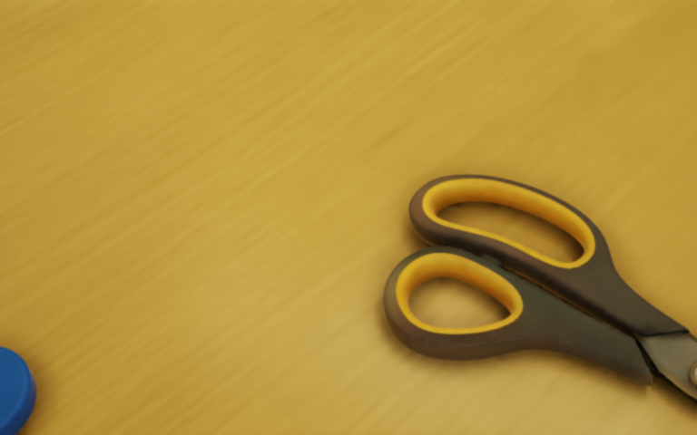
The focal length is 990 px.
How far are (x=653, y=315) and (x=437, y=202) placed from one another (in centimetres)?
8.6

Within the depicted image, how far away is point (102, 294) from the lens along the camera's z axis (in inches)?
13.94

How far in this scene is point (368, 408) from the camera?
1.028 feet

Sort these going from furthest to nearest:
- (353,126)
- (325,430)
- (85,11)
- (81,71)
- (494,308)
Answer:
(85,11)
(81,71)
(353,126)
(494,308)
(325,430)

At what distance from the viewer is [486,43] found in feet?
1.399

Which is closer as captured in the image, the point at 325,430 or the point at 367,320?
the point at 325,430

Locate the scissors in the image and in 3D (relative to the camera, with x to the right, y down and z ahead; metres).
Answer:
[538,313], at (0.061, 0.031, 0.319)

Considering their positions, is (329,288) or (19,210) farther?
(19,210)

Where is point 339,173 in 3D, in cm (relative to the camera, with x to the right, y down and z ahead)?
(-0.3, -1.7, 38.3)

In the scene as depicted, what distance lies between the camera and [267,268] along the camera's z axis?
0.355m

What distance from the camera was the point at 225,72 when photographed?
0.430 m

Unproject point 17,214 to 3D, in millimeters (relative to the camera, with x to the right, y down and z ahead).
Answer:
(-129, -1, 384)

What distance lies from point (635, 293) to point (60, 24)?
294 mm

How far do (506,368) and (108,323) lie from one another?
0.454ft

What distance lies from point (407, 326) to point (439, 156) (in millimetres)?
89

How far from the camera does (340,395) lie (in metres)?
0.317

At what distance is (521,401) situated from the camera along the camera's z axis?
0.310m

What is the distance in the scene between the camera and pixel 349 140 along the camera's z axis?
39.4cm
